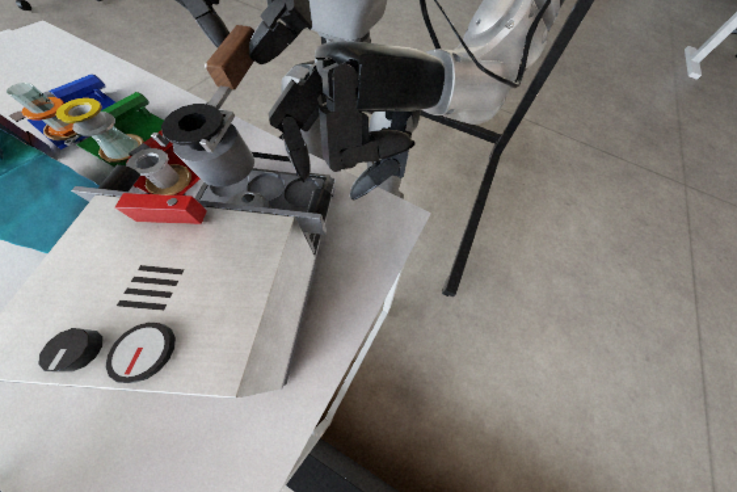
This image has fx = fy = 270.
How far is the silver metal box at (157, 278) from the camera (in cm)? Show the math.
True size ≈ 12.5 cm
Edges: (150, 392), (164, 194)
Apparent size = √((164 − 150)² + (392 − 194)²) = 198 px
Depth = focal length × true size / apparent size = 270 × 12.5 / 198 = 17.0 cm
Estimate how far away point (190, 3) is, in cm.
21.7
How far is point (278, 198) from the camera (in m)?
0.322
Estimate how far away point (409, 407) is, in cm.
86.2
